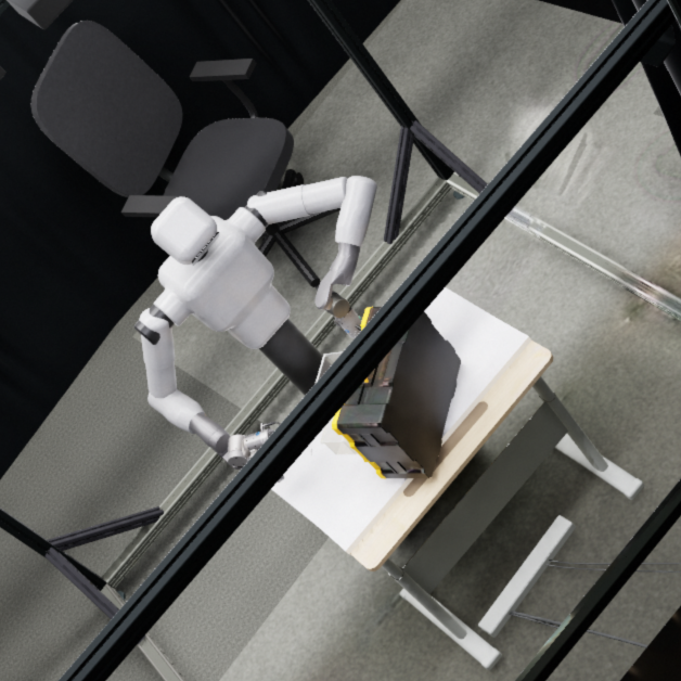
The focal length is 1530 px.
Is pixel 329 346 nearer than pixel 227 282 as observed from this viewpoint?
No

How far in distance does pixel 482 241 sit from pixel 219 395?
3.08 m

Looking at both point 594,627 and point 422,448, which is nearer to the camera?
point 422,448

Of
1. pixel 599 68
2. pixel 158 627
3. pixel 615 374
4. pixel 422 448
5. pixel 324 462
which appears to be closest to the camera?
pixel 599 68

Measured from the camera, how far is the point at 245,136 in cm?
584.8

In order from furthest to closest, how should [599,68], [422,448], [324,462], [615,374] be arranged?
[615,374]
[324,462]
[422,448]
[599,68]

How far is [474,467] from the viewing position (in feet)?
16.84

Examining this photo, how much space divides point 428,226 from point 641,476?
1494mm

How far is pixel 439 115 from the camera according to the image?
20.189 ft

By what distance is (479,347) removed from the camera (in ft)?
14.43

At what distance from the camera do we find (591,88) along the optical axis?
298.0cm

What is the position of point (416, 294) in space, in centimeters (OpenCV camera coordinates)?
(14.6, -8.8, 292.2)

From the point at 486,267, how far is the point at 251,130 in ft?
3.48

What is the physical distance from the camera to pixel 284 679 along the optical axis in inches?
199.15

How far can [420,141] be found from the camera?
558.2 cm

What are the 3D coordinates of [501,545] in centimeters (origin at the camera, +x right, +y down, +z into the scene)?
(51.8, 66.1, 491.4)

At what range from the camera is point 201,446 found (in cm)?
582.9

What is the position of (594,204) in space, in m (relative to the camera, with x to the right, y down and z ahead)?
(0.914, -0.489, 5.490)

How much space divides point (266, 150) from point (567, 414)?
176.7cm

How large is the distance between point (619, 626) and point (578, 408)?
80.1 cm

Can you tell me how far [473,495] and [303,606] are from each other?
957mm

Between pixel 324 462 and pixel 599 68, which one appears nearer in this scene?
pixel 599 68

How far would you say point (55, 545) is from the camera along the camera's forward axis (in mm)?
5307
